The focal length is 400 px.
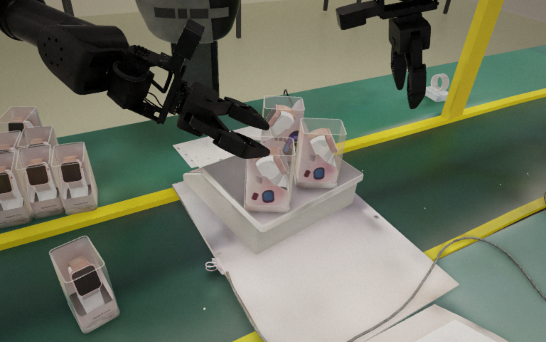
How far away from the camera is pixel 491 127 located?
4.479ft

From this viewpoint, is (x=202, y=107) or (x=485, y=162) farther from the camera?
(x=485, y=162)

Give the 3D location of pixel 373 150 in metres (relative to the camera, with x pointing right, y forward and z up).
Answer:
(0.303, 1.207, 0.061)

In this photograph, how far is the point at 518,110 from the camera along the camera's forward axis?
4.853 ft

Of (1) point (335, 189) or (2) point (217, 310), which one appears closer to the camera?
(2) point (217, 310)

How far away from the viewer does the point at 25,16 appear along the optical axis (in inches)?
26.46

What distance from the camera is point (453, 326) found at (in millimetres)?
703

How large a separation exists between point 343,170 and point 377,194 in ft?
0.592

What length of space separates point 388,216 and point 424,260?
0.532ft

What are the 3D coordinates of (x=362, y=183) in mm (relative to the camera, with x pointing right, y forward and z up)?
(238, 1072, -33)

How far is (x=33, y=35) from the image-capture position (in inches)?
26.47

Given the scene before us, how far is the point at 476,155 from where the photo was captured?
1213 millimetres

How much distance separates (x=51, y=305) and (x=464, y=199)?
0.964 meters

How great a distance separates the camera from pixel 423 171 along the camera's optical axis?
1.132 meters

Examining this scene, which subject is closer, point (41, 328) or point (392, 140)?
point (41, 328)

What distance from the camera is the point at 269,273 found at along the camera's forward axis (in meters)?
0.778

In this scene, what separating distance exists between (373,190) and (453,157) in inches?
12.86
